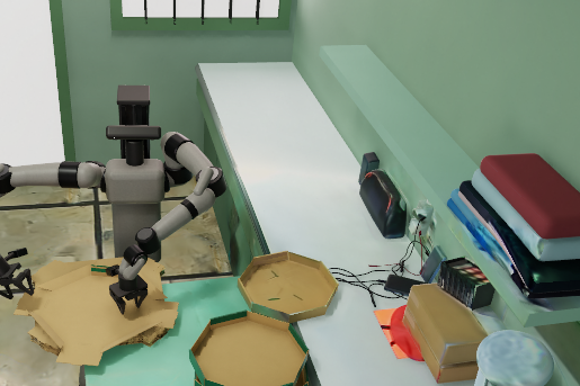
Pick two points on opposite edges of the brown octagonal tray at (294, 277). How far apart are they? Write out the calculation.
True size ≈ 31.2 cm
Opposite edges: (243, 272), (331, 300)
Apparent size = √((331 − 243)² + (300 − 272)²) = 92 px
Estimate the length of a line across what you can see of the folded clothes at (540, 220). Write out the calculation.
True size ≈ 25.2 cm
Opposite edges: (500, 265), (573, 186)
Apparent size = √((573 − 500)² + (265 − 186)²) = 108 px
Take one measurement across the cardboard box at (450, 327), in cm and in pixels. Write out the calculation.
True size ≈ 28.0 cm
Opposite edges: (426, 283), (469, 361)
Apparent size = √((469 − 426)² + (361 − 283)²) = 89 px
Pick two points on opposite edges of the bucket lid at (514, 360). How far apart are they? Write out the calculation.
True size ≈ 19.8 cm
Opposite edges: (476, 360), (553, 360)
Apparent size = 553 − 476 = 77 px
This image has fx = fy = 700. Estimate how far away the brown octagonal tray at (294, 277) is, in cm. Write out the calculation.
Depth = focal length × true size / apparent size = 700 × 31.2 / 92 = 237.4 cm
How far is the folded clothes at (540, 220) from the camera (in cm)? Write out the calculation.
Depth = focal length × true size / apparent size = 700 × 25.2 / 108 = 163.3 cm
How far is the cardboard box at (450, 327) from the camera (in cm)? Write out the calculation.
Depth = focal length × true size / apparent size = 700 × 28.0 / 89 = 220.2 cm
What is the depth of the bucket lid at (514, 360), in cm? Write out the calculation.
Depth = focal length × true size / apparent size = 700 × 19.8 / 77 = 180.0 cm
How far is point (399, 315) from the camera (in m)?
2.289
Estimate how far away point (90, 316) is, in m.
2.161
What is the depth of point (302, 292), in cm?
235.8
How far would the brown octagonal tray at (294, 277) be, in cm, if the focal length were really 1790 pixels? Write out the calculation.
Depth = focal length × true size / apparent size = 1790 × 31.2 / 92 = 607.0 cm
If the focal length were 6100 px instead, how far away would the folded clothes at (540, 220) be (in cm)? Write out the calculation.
Depth = focal length × true size / apparent size = 6100 × 25.2 / 108 = 1423.3 cm
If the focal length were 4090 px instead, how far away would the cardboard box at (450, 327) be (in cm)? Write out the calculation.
Depth = focal length × true size / apparent size = 4090 × 28.0 / 89 = 1286.7 cm
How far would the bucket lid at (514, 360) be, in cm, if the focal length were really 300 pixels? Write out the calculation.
Depth = focal length × true size / apparent size = 300 × 19.8 / 77 = 77.1 cm
